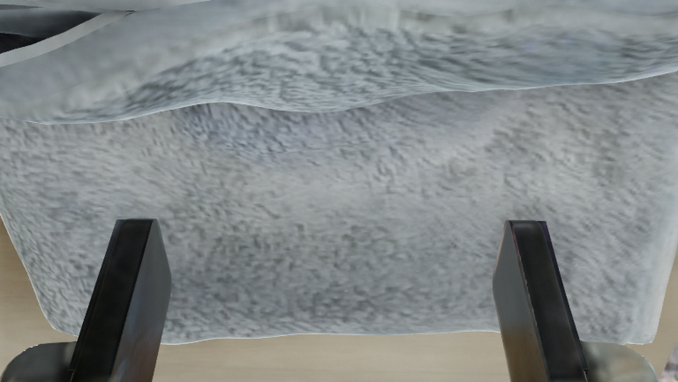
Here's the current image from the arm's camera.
**The spot at pixel [671, 31] or the spot at pixel [372, 289]: which one is nearer the camera? Reply in plain English.**
Closer: the spot at pixel [671, 31]

**The spot at pixel [583, 21] or the spot at pixel [180, 193]: which one is nearer the camera? Reply in plain English.**
Closer: the spot at pixel [583, 21]

**The spot at pixel [440, 353] or the spot at pixel [662, 265]: which one is nearer the camera? Reply in plain English.**
Closer: the spot at pixel [662, 265]

**i need the depth for the spot at pixel [30, 114]
Reply in plain English.**
I'd say 109 mm.

**What's the spatial distance between the spot at pixel [662, 265] and the spot at pixel [583, 21]? Reply in plain English.**
About 89 mm apart.

